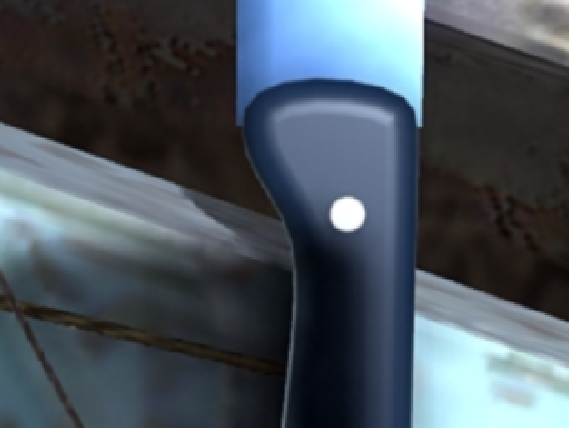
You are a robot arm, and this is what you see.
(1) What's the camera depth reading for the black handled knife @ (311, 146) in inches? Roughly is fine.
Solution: The distance between the lens and the black handled knife @ (311, 146) is 6 inches.
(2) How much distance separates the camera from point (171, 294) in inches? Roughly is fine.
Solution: Point (171, 294) lies at roughly 7 inches from the camera.
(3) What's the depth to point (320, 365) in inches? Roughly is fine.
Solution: Point (320, 365) lies at roughly 6 inches from the camera.
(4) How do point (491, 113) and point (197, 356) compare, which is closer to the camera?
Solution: Between point (491, 113) and point (197, 356), the one closer to the camera is point (197, 356).
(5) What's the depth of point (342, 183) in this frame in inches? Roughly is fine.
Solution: In camera coordinates, point (342, 183) has a depth of 6 inches.
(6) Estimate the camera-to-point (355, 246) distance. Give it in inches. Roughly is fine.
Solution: In camera coordinates, point (355, 246) has a depth of 6 inches.
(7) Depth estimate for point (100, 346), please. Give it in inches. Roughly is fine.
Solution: The estimated depth of point (100, 346) from the camera is 7 inches.
